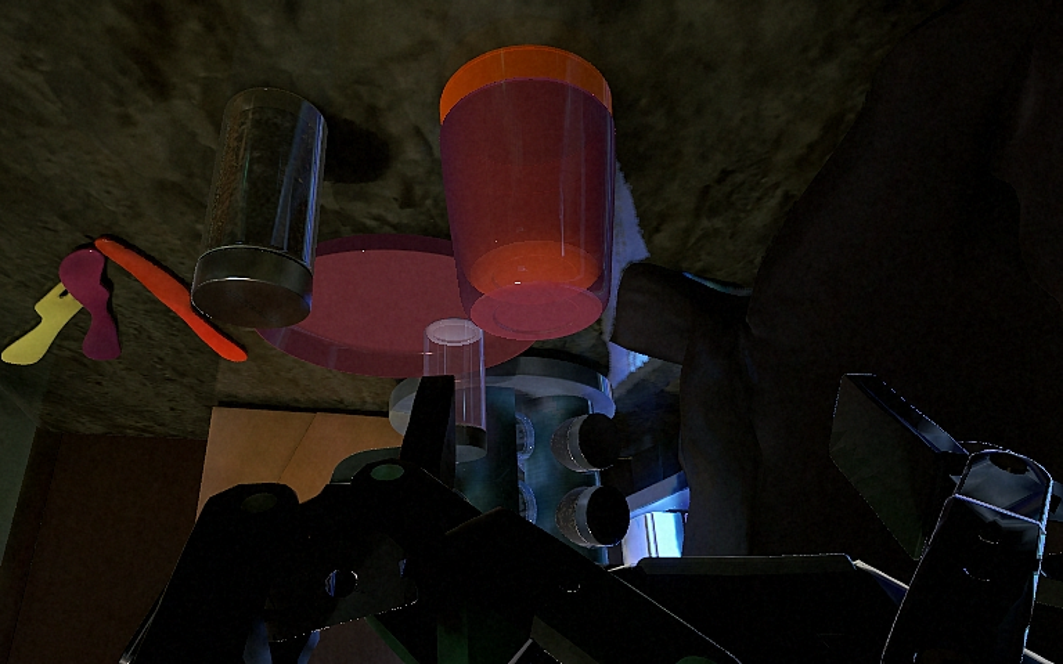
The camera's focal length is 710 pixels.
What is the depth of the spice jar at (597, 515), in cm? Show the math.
Actual span ≈ 5.5 cm
Endpoints: (556, 515), (629, 515)
Apparent span = 629 - 556 = 73 px
Distance = focal length · actual span / apparent span = 710 · 5.5 / 73 = 53.5 cm
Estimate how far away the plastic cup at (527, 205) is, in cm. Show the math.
Actual span ≈ 10.2 cm
Endpoints: (527, 77), (527, 339)
Apparent span = 339 - 77 = 262 px
Distance = focal length · actual span / apparent span = 710 · 10.2 / 262 = 27.6 cm
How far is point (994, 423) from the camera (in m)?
0.377
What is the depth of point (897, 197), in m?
0.355
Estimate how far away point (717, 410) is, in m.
0.481
